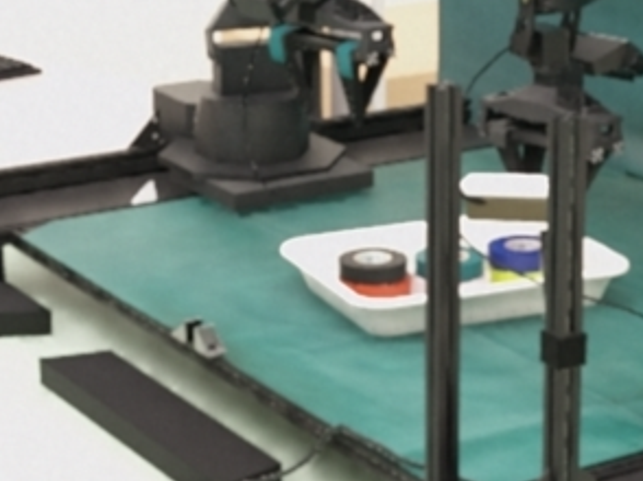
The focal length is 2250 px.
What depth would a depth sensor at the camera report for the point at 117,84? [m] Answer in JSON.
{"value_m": 3.54}

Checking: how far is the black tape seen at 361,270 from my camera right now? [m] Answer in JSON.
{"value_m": 2.19}

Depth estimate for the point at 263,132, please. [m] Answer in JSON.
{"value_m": 2.57}

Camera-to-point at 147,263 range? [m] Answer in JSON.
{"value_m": 2.35}

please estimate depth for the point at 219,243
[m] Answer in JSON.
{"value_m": 2.41}

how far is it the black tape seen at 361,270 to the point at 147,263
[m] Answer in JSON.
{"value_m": 0.27}

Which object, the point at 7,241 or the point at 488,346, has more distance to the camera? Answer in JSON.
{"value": "point at 7,241"}

